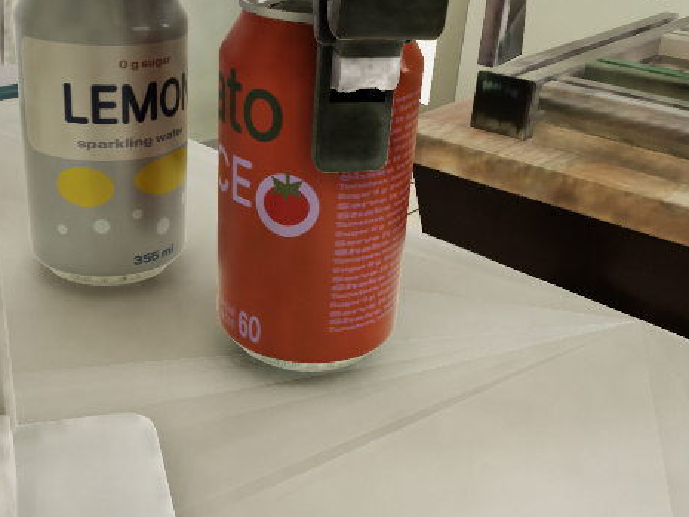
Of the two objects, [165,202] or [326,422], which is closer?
[326,422]

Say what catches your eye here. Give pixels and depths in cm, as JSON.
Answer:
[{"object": "gray can", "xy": [86, 202], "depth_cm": 31.4}]

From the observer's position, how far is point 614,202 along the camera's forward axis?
49.5 cm

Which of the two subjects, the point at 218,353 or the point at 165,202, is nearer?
the point at 218,353

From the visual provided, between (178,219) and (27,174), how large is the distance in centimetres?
6.2

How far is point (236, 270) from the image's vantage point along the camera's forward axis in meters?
0.278

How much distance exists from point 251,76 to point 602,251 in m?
0.341

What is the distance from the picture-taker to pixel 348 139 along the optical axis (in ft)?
0.793

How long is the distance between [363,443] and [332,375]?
0.037 meters

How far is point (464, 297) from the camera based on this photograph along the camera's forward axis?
0.359 m

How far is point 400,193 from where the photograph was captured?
27.1 centimetres

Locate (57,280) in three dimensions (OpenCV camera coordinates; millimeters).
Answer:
(-118, 9, 339)

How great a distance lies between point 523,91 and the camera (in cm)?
54.0

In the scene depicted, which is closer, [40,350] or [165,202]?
[40,350]

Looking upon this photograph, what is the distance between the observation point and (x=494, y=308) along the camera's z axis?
1.156ft

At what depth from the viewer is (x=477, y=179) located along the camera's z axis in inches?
21.40

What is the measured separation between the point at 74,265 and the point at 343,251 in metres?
0.123

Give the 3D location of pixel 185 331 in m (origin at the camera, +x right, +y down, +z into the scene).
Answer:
(-0.060, 0.027, 0.314)
